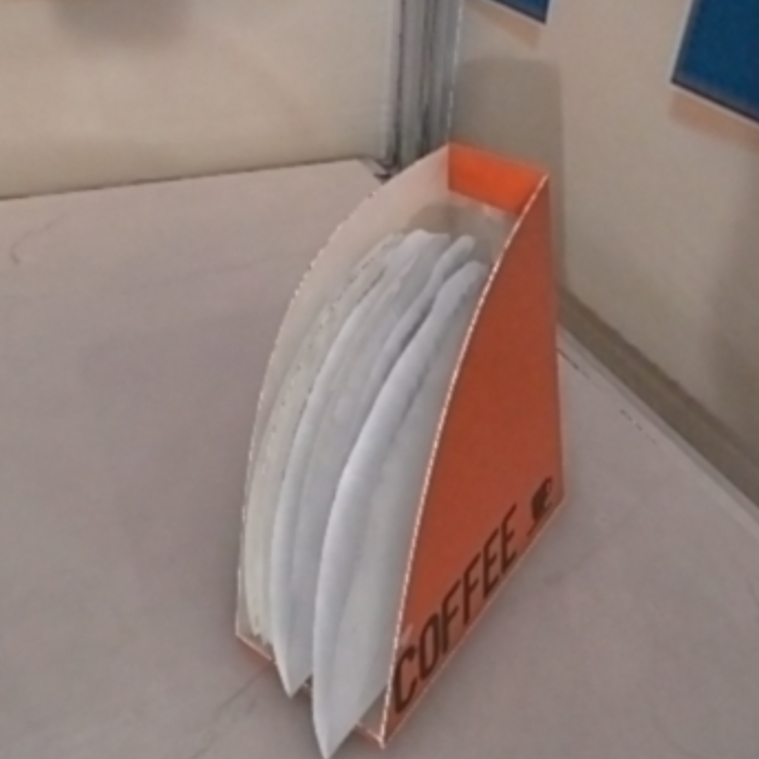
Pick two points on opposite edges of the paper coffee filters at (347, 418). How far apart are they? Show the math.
Physical span ≈ 13.0 cm
Endpoints: (273, 647), (406, 236)
Span in the image = √((406 − 273)² + (647 − 236)²) = 432 px
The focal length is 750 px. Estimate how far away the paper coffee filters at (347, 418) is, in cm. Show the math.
Distance = focal length × physical span ÷ span in the image = 750 × 13.0 ÷ 432 = 22.6 cm
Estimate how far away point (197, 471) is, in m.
0.305
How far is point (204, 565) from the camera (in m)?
0.269
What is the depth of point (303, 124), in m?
0.560
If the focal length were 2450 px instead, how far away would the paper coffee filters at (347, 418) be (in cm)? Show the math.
Distance = focal length × physical span ÷ span in the image = 2450 × 13.0 ÷ 432 = 73.7 cm
